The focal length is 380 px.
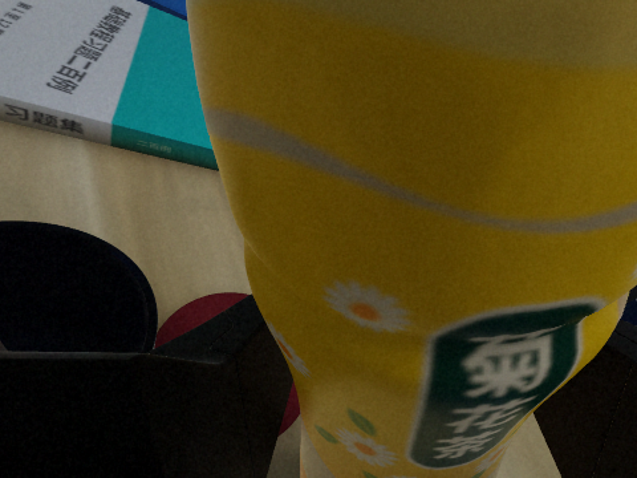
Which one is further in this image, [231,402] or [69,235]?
[69,235]

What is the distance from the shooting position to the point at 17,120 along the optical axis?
0.870ft

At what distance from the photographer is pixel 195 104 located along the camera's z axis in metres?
0.326

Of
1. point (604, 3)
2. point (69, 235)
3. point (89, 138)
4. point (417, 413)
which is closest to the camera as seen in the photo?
point (604, 3)

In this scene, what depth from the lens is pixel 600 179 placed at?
0.025 metres

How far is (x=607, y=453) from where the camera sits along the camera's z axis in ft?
0.202

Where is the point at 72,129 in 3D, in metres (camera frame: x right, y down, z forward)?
(-0.164, -0.074, 0.274)

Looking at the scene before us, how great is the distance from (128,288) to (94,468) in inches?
4.76

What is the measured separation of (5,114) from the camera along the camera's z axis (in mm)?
262

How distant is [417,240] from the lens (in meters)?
0.030

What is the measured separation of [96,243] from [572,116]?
0.159 meters

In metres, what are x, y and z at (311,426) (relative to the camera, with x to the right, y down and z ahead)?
(-0.001, 0.040, 0.082)

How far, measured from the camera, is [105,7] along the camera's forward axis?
0.358 metres

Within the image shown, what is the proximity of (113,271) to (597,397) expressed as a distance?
0.159 meters

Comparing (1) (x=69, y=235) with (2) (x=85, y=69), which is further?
(2) (x=85, y=69)

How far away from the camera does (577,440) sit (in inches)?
2.71

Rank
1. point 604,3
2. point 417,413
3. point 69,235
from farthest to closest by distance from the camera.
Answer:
point 69,235, point 417,413, point 604,3

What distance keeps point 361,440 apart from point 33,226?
5.42 inches

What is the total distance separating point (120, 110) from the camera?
0.285 metres

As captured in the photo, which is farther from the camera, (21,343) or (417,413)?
(21,343)

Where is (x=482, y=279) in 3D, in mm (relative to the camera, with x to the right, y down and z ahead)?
(14, 3, 31)

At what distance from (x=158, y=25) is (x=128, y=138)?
0.161m

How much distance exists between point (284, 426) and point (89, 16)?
1.185ft
